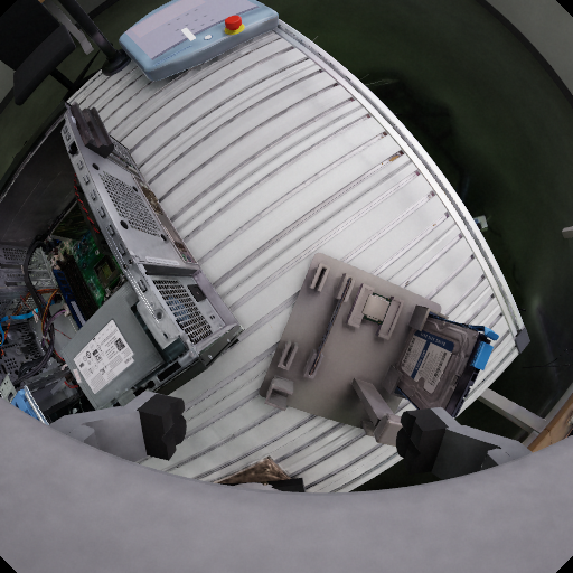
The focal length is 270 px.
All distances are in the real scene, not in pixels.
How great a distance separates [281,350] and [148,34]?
639 mm

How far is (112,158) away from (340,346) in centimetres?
40.6

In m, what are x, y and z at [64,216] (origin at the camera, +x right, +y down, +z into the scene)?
(-0.316, -0.099, 0.285)

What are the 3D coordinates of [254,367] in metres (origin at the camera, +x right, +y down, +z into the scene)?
(-0.045, 0.115, 0.372)

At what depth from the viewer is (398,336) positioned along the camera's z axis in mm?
360

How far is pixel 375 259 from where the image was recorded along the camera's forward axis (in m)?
0.364

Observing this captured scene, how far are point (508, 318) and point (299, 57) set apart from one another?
587mm

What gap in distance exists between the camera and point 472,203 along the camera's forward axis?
1136 millimetres

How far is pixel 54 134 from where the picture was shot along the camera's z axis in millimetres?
225

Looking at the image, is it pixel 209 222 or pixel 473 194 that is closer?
pixel 209 222

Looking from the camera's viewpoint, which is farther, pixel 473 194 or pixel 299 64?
pixel 473 194

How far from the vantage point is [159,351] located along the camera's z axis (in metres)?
0.205

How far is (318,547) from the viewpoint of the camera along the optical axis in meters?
0.023

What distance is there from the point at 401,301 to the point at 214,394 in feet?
0.987

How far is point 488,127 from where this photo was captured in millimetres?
1117

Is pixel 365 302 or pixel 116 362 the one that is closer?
pixel 116 362

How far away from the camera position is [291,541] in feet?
0.079
